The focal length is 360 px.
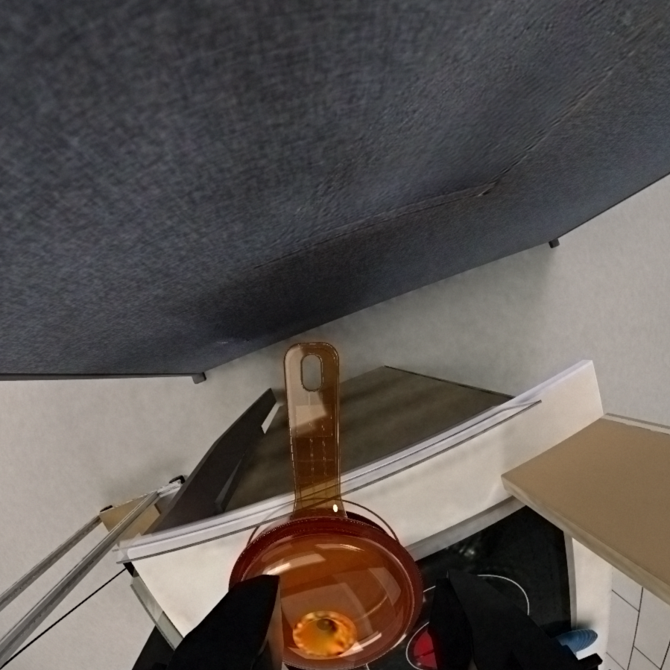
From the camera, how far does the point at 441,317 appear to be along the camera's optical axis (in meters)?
0.86

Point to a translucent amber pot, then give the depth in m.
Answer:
(318, 453), 0.137 m

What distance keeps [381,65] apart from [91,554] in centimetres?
69.9

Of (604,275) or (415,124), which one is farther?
(604,275)

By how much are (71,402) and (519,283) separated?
125.3cm

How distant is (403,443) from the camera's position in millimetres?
285

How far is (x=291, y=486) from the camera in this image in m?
0.28

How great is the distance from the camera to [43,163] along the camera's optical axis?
84 millimetres

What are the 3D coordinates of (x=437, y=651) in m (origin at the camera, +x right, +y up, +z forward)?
(0.026, -0.080, 0.064)

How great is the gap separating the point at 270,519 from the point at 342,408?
15.41 inches

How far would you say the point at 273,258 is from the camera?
28.2cm

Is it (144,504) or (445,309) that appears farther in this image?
(445,309)

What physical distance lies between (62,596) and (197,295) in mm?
488

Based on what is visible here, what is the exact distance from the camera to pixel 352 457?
11.76 inches

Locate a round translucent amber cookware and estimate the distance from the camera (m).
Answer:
(358, 563), 0.118 m

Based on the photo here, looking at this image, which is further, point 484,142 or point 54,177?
point 484,142

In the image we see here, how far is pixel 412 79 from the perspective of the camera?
123 mm

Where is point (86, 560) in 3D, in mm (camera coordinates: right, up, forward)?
(-404, -358, 403)

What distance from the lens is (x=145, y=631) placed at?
30.22 inches
